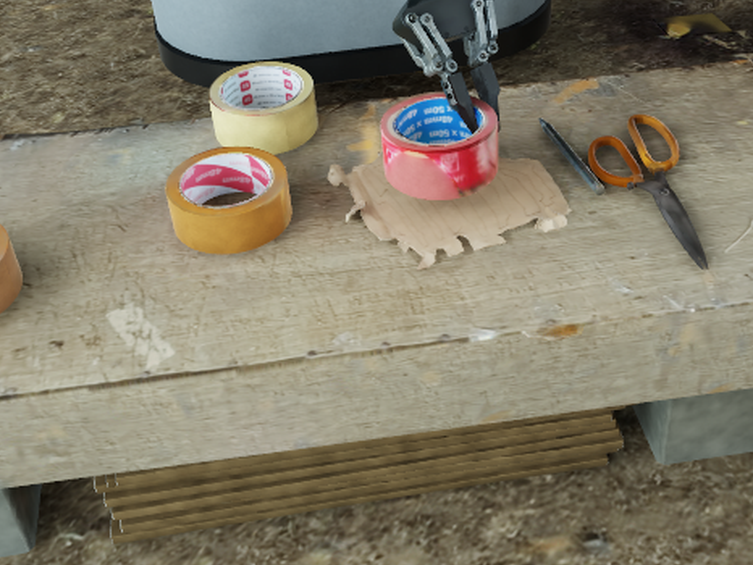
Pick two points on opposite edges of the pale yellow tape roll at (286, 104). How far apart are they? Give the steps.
Physical size ≈ 9.9 cm
Edge pixels: (211, 117), (314, 100)
Size in the image = √((314 - 211)² + (117 - 100)²) = 104 px
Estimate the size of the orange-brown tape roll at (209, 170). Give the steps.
Physical size ≈ 10.2 cm
Edge pixels: (171, 213), (289, 186)
Size in the image = √((289 - 171)² + (213 - 186)²) = 121 px
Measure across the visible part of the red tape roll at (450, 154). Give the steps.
Physical size ≈ 9.8 cm
Edge pixels: (383, 146), (497, 146)
Size in the image = 497 - 383 = 114 px
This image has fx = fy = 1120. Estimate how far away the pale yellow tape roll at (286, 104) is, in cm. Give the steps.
Depth = focal length · physical size / size in the image = 1120 · 9.9 / 104 = 106.6 cm
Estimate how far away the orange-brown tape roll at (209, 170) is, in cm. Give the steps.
Depth = focal length · physical size / size in the image = 1120 · 10.2 / 121 = 94.4 cm
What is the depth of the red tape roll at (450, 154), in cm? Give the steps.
Depth = focal length · physical size / size in the image = 1120 · 9.8 / 114 = 96.3 cm
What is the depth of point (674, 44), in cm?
175.3
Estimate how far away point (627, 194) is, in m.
1.00
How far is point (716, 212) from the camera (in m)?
0.98
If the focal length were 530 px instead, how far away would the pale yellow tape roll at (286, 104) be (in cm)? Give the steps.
Depth = focal length · physical size / size in the image = 530 · 9.9 / 104 = 50.5 cm
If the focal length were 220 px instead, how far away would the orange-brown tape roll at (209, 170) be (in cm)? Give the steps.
Depth = focal length · physical size / size in the image = 220 · 10.2 / 121 = 18.5 cm
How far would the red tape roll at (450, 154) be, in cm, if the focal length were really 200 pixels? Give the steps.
Depth = focal length · physical size / size in the image = 200 · 9.8 / 114 = 17.2 cm
